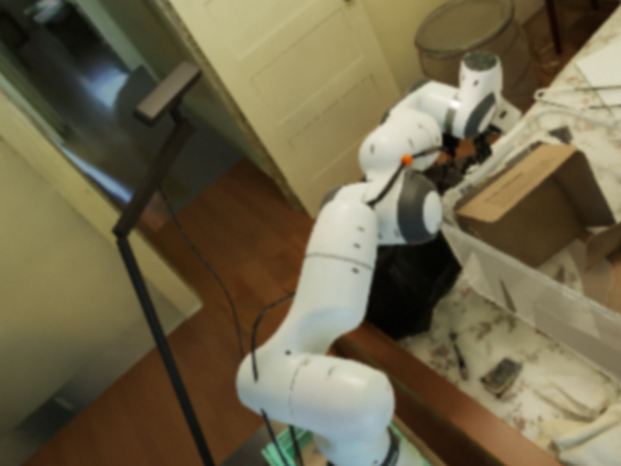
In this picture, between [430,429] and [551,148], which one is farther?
[430,429]

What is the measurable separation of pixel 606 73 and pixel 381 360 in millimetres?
1064

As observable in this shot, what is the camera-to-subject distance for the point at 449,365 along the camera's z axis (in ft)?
4.304

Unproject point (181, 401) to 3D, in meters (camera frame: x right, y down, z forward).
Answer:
(-0.265, 0.346, 1.232)

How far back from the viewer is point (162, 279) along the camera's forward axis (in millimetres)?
2791

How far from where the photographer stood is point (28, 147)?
7.323ft

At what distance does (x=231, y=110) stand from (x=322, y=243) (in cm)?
189.4

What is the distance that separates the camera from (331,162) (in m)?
2.939

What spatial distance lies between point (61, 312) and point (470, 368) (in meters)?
1.946

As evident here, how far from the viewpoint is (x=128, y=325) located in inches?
111.08

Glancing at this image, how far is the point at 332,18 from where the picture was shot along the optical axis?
2600mm

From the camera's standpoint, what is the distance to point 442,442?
4.768 feet

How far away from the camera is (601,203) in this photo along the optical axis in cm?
131.5

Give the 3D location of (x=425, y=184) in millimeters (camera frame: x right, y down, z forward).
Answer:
(184, -77, 977)

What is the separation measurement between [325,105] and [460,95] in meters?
1.556

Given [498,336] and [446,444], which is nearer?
[498,336]

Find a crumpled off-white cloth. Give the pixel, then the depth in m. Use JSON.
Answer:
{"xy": [584, 404], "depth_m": 1.115}

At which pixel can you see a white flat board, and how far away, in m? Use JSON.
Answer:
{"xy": [608, 61], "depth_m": 1.714}

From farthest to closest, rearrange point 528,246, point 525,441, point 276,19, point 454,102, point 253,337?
1. point 276,19
2. point 528,246
3. point 454,102
4. point 525,441
5. point 253,337
